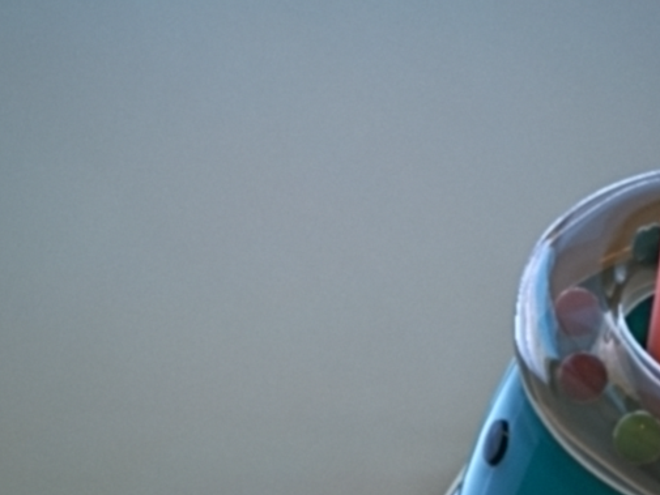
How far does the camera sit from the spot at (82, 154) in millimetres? 566 millimeters
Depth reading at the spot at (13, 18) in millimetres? 608 millimeters
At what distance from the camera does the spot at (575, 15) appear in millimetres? 624 millimeters
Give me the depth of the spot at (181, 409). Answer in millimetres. 500 millimeters
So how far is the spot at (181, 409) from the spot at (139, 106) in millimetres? 101 millimeters
